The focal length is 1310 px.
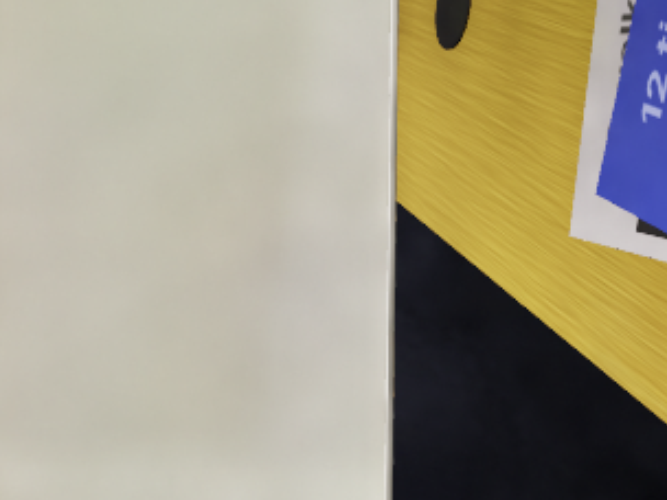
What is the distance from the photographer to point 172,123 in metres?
0.125

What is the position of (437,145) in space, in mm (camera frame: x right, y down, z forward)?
(77, -77, 984)

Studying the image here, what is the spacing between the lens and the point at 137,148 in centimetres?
12.5

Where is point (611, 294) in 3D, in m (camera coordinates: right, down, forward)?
(0.154, 0.025, 0.740)

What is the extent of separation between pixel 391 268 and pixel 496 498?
3.956 feet

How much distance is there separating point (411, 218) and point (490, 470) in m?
0.272

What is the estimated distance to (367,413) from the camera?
0.408 feet

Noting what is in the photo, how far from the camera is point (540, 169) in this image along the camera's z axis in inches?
32.55

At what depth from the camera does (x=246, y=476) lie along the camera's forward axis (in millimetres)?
124

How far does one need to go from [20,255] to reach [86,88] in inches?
0.68

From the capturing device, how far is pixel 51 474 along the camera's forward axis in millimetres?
123

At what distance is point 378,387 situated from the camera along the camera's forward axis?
125 millimetres

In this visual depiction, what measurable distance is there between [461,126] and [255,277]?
831 millimetres

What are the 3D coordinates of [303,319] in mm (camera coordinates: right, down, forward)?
(-3, 7, 125)

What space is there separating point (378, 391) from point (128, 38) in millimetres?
41

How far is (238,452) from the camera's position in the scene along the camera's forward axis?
4.87 inches

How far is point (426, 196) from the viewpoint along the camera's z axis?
0.999 m
